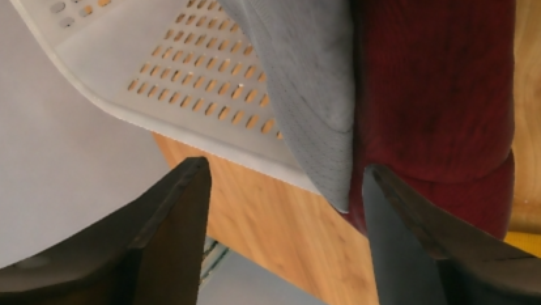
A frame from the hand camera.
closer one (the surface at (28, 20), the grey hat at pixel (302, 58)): grey hat at pixel (302, 58)
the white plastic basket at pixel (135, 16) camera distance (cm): 34.8
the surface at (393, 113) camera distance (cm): 14.4
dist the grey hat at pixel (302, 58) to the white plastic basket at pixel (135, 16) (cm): 22.4
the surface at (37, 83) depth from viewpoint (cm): 50.5
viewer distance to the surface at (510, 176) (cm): 16.4
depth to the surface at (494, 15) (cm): 11.6
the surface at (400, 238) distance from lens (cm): 10.6
